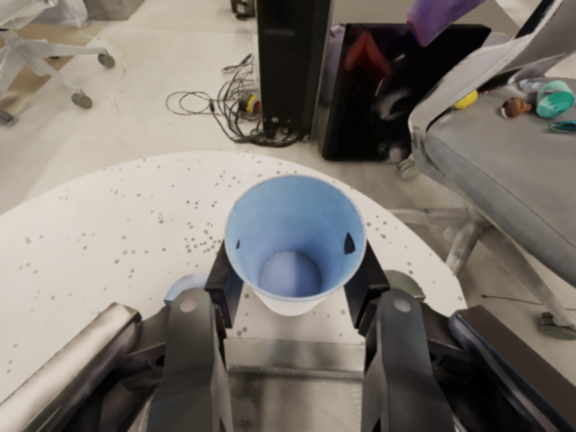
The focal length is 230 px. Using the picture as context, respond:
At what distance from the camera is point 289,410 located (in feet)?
0.602

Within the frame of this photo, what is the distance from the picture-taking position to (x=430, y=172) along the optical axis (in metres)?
0.504

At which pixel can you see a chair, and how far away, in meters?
(28, 53), 1.073 meters

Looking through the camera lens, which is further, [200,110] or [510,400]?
[200,110]

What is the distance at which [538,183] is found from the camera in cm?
37.3

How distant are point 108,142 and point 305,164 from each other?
86.9 centimetres

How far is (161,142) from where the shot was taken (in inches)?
40.66

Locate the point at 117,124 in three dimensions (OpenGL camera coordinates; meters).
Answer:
(-0.792, 0.423, -1.090)

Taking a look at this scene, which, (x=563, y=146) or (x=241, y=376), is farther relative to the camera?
(x=563, y=146)

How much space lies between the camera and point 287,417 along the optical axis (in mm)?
182

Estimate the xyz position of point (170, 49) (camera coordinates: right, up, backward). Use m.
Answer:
(-0.719, 1.018, -1.439)

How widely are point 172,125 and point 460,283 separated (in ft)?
4.236

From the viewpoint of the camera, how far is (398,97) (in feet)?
2.363

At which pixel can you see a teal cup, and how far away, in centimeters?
(551, 101), 47.7 centimeters

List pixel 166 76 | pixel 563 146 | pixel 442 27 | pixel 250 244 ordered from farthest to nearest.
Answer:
pixel 166 76 → pixel 563 146 → pixel 442 27 → pixel 250 244

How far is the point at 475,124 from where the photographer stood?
45.5 centimetres

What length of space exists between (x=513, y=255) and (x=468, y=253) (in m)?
0.119

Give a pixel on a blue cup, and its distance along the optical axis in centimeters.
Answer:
(275, 215), 11.1 centimeters

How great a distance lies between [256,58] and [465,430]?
5.496 ft

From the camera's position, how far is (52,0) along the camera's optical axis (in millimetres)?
1046
